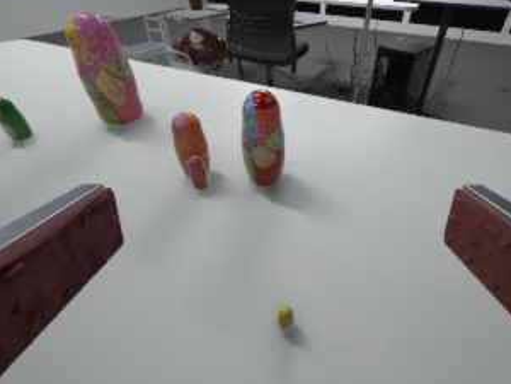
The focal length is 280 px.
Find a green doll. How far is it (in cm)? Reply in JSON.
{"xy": [7, 120], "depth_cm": 43.0}
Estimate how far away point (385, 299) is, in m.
0.262
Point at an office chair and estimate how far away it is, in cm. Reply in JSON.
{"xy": [258, 41], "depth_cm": 165.8}
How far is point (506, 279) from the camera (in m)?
0.056
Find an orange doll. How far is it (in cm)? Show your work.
Location: (186, 125)
Opposite edges: (185, 112), (192, 155)
Apparent span = sqrt((192 - 185)^2 + (155 - 112)^2) = 44 px
Physical span ≈ 5.4 cm
Depth = focal length * physical span / apparent span = 280 * 5.4 / 44 = 34.4 cm
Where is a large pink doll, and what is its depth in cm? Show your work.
Location: (116, 115)
Opposite edges: (112, 88), (118, 125)
Apparent span = sqrt((118 - 112)^2 + (125 - 88)^2) = 37 px
Physical span ≈ 6.4 cm
Depth = focal length * physical span / apparent span = 280 * 6.4 / 37 = 48.4 cm
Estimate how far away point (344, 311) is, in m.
0.252
